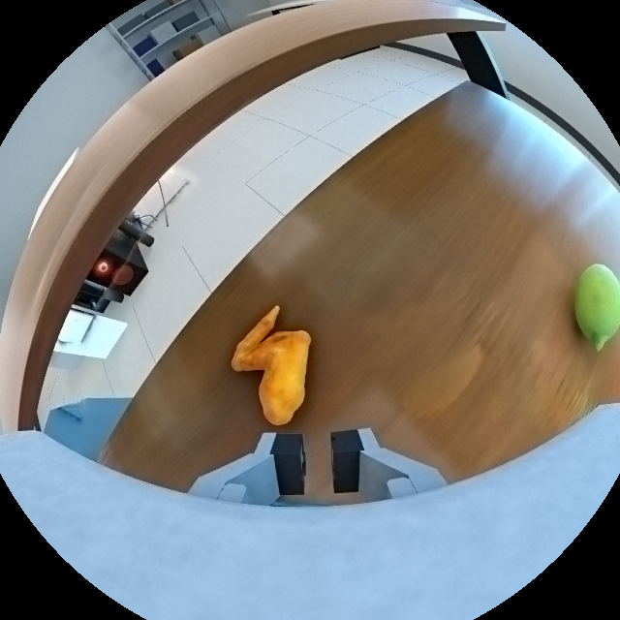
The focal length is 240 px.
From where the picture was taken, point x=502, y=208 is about 14 centimeters away.
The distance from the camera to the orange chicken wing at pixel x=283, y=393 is 13 centimeters.
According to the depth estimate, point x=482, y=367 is 12 centimeters from the camera.
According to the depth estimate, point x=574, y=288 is 11 centimeters from the camera.
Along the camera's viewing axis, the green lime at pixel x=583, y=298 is 9 centimeters out.
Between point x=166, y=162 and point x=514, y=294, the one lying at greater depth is point x=514, y=294.
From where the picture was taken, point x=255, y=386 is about 16 centimeters away.
